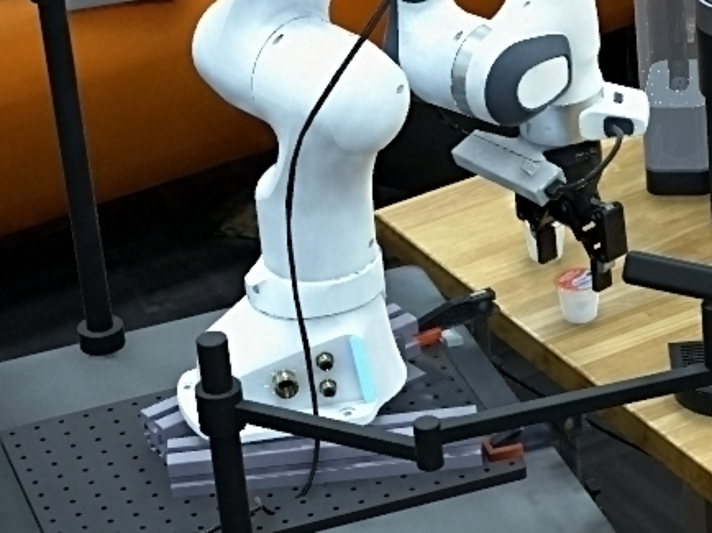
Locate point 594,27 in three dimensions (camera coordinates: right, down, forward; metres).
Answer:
(0.236, -0.237, 3.471)

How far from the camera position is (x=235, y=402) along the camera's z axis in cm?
308.2

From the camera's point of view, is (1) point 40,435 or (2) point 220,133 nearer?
(1) point 40,435

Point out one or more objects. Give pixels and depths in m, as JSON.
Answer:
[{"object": "white coffee pod", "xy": [571, 292], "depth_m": 3.620}]

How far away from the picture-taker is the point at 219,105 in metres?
5.22

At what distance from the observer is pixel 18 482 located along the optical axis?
11.318 ft

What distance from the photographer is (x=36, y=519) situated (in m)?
3.38

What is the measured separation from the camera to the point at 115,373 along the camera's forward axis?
3.63 m

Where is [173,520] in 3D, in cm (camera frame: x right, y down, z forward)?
(-17.4, 24.2, 334.3)

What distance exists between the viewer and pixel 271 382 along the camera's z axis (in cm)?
335.2

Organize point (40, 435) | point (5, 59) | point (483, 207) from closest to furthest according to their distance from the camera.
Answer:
point (40, 435) → point (483, 207) → point (5, 59)

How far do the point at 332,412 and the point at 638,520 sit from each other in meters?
1.36

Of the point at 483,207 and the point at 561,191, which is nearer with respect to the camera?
the point at 561,191

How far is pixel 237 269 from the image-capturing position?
536.5 cm

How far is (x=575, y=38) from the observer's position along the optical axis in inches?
135.94

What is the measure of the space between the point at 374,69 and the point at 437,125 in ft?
6.22

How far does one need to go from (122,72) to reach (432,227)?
4.407 feet

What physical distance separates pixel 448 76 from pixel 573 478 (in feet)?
1.35
